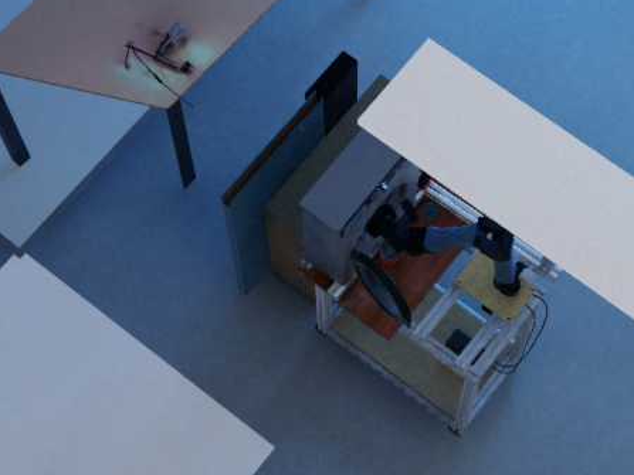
range to the round washing machine door at (379, 285) (metres): 4.54
line length the round washing machine door at (379, 285) to the spot at pixel (385, 228) (metres): 0.18
greater camera distance (the spot at pixel (385, 228), the spot at pixel (481, 386)): spot at pixel (481, 386)
the spot at pixel (454, 240) depth (metres): 4.40
the spot at pixel (351, 316) vs the spot at pixel (377, 227) depth delta (metres): 0.88
the spot at pixel (522, 267) distance to camera (metres): 4.75
the spot at pixel (427, 261) depth from viewpoint (metres): 4.79
Distance (the spot at pixel (351, 316), the spot at pixel (377, 227)) (metres): 0.94
